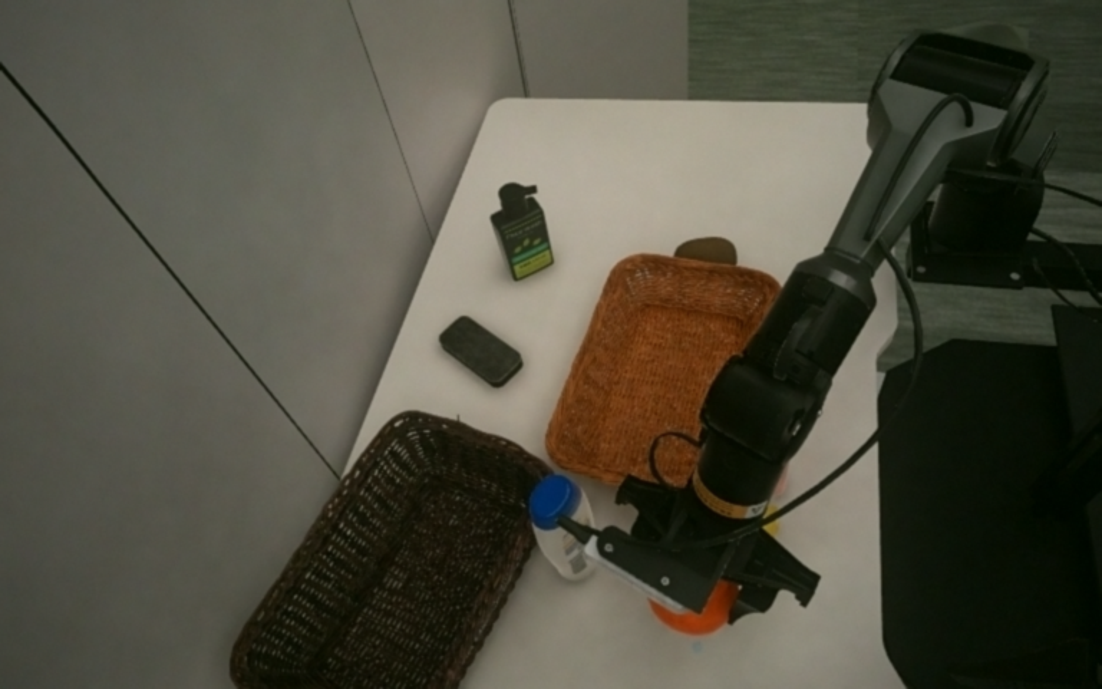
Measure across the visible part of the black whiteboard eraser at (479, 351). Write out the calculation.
True size ≈ 5.3 cm
Edges: (467, 368), (493, 334)
Apparent size = √((493 - 467)² + (368 - 334)²) = 43 px
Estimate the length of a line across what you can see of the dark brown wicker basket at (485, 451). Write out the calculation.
True size ≈ 20.3 cm
Edges: (310, 526), (490, 632)
Apparent size = √((490 - 310)² + (632 - 526)²) = 209 px
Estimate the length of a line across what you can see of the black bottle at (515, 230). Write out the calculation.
True size ≈ 6.6 cm
Edges: (496, 236), (546, 222)
Apparent size = √((546 - 496)² + (236 - 222)²) = 52 px
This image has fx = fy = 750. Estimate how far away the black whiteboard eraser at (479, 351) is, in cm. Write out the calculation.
Depth = focal length · true size / apparent size = 750 · 5.3 / 43 = 92.4 cm
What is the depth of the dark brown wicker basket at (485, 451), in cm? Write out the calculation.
Depth = focal length · true size / apparent size = 750 · 20.3 / 209 = 72.8 cm
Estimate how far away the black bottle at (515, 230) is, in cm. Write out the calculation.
Depth = focal length · true size / apparent size = 750 · 6.6 / 52 = 95.2 cm
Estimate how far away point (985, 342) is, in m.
0.850
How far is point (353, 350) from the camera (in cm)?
88.5
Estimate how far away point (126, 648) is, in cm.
56.4
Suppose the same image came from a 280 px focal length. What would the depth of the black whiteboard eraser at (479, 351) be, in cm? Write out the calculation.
Depth = focal length · true size / apparent size = 280 · 5.3 / 43 = 34.5 cm
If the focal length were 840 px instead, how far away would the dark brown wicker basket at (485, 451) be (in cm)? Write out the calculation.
Depth = focal length · true size / apparent size = 840 · 20.3 / 209 = 81.6 cm
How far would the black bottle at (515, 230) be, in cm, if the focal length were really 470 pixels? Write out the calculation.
Depth = focal length · true size / apparent size = 470 · 6.6 / 52 = 59.7 cm
